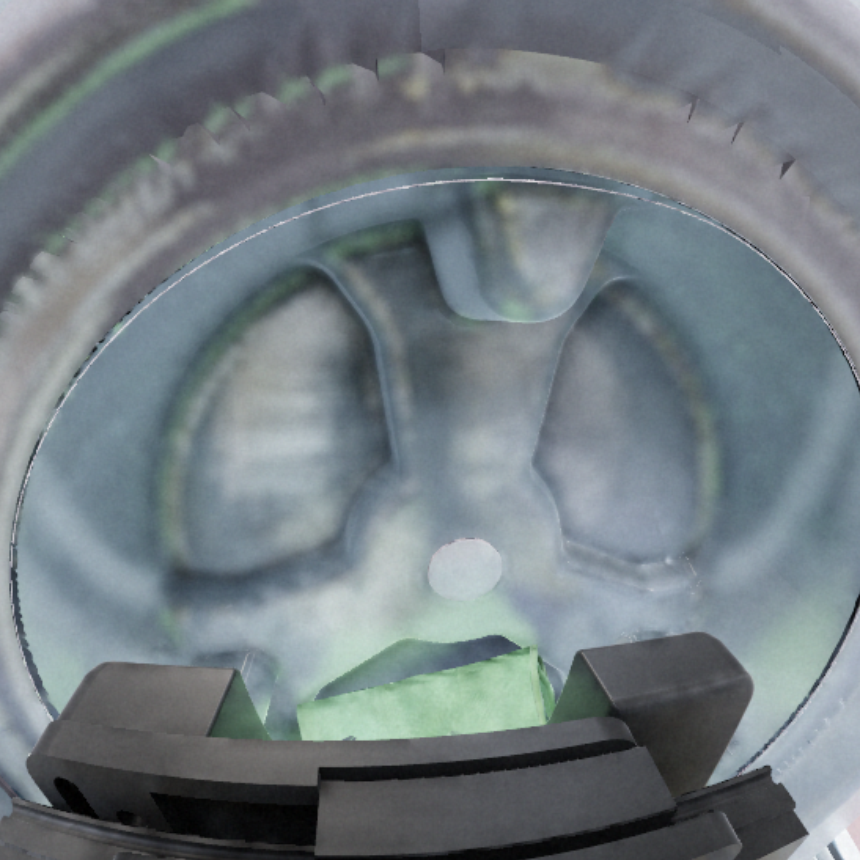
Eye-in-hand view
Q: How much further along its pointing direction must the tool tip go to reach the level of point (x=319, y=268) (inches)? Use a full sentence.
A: The axial distance from the jaws to point (x=319, y=268) is 1.6 in.
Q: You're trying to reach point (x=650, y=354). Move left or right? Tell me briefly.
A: Relative to the gripper, point (x=650, y=354) is on the right.
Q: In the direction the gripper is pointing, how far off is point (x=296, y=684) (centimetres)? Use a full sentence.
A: The along-axis distance from the fingertips to point (x=296, y=684) works out to 4.4 cm.
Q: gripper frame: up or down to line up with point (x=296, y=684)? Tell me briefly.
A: Shift down.
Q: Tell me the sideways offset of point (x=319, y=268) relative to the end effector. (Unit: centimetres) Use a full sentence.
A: Measured sideways from the fingers, the position of point (x=319, y=268) is 2.2 cm to the left.
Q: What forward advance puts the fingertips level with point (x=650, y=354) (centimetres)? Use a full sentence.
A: Measured along the approach axis, the fingertips are short of point (x=650, y=354) by 4.9 cm.
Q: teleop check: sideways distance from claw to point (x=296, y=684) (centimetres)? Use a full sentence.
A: Laterally, point (x=296, y=684) lies away from the gripper tips by 4.2 cm to the left.
